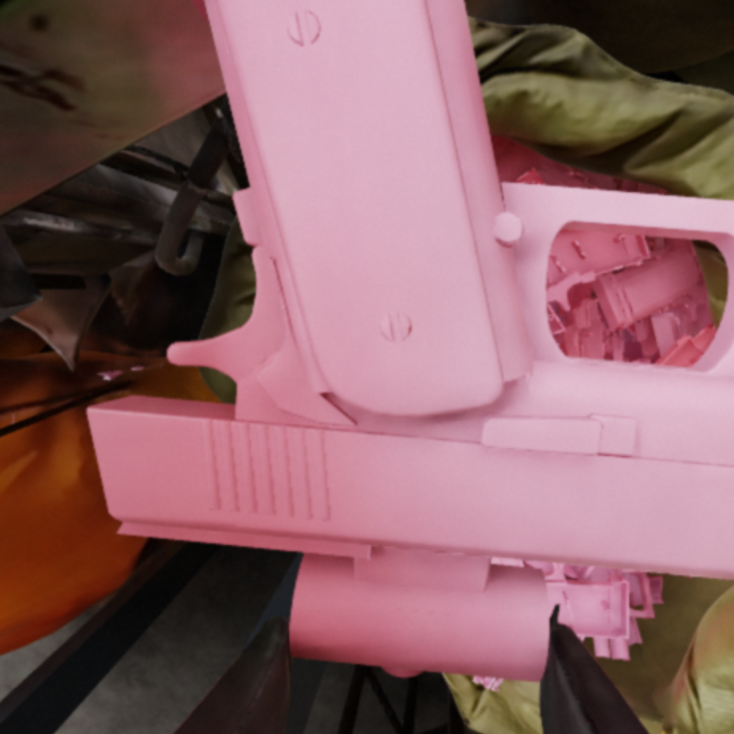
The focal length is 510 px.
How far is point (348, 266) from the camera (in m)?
0.073
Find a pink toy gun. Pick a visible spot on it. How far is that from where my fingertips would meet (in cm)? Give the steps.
Where the fingertips would meet: at (418, 642), depth ≈ 9.4 cm
Pink toy gun: at (423, 277), depth ≈ 7.3 cm
Forward = object depth − fingertip depth = 7.3 − 9.4 = -2.1 cm
Right of the fingertips ≈ 0.1 cm
Down from the fingertips ≈ -6.4 cm
Total distance = √(forward² + right² + down²) = √((-2.1)² + 0.1² + (-6.4)²) = 6.7 cm
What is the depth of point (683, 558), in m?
0.081
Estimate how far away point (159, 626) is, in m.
1.133
